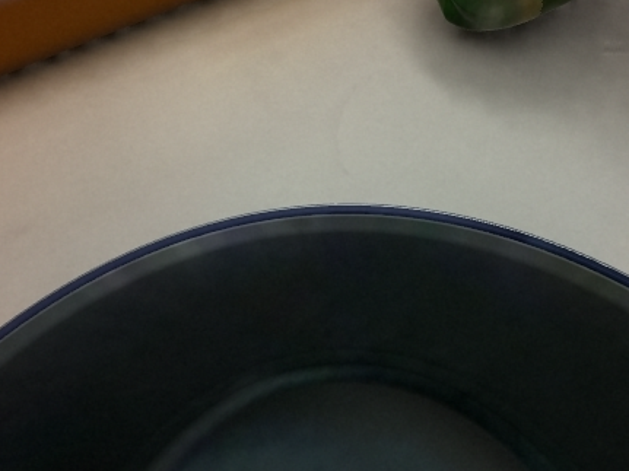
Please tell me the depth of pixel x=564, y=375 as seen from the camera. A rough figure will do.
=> 0.10 meters.
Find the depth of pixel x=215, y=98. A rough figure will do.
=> 0.23 meters.
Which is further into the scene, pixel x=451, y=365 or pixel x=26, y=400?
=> Pixel x=451, y=365.
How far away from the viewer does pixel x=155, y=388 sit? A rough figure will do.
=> 0.12 meters.
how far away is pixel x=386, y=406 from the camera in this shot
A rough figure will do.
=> 0.15 meters.
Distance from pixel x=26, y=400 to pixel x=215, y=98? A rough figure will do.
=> 0.17 meters.
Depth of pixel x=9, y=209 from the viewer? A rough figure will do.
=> 0.21 meters.
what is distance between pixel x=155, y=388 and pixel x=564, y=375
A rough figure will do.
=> 0.10 meters.
